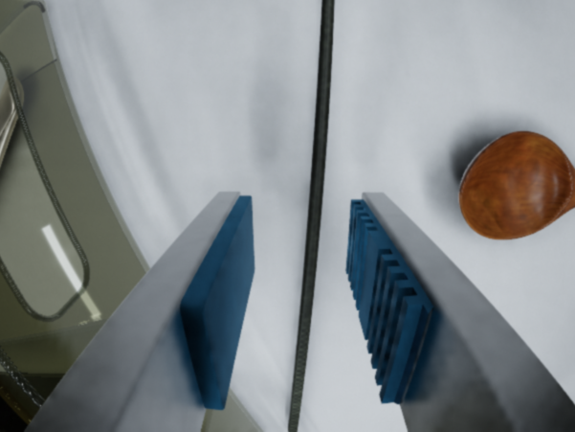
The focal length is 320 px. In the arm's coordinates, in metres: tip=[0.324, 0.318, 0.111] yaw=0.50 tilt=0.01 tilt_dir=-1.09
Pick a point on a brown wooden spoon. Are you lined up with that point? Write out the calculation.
Brown wooden spoon: pixel (506, 182)
Spot straight below the gripper: (299, 197)
Error right in the picture ≈ 0.083 m
Error up in the picture ≈ 0.008 m
Picture right, in the arm's axes = (cos(yaw), sin(yaw)) = (cos(0.50), sin(0.50)) = (0.878, 0.479)
Picture up, in the arm's axes = (-sin(yaw), cos(yaw)) = (-0.479, 0.878)
Move = error right × picture right + error up × picture up = 0.083 × (0.878, 0.479) + 0.008 × (-0.479, 0.878) = (0.069, 0.047) m
Goal = tip + move = (0.324, 0.318) + (0.069, 0.047) = (0.393, 0.365) m
Distance to move = √(0.069² + 0.047²) = 0.083 m
Lined up (within 0.02 m)? 0.083 ≥ 0.02, so no
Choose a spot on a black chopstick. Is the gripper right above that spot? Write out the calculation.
Black chopstick: pixel (318, 195)
Spot straight below the gripper: (299, 197)
Error right in the picture ≈ 0.006 m
Error up in the picture ≈ 0.002 m
Picture right, in the arm's axes = (cos(yaw), sin(yaw)) = (cos(0.50), sin(0.50)) = (0.878, 0.479)
Picture up, in the arm's axes = (-sin(yaw), cos(yaw)) = (-0.479, 0.878)
Move = error right × picture right + error up × picture up = 0.006 × (0.878, 0.479) + 0.002 × (-0.479, 0.878) = (0.004, 0.005) m
Goal = tip + move = (0.324, 0.318) + (0.004, 0.005) = (0.328, 0.323) m
Distance to move = √(0.004² + 0.005²) = 0.006 m
Lined up (within 0.02 m)? 0.006 < 0.02, so yes
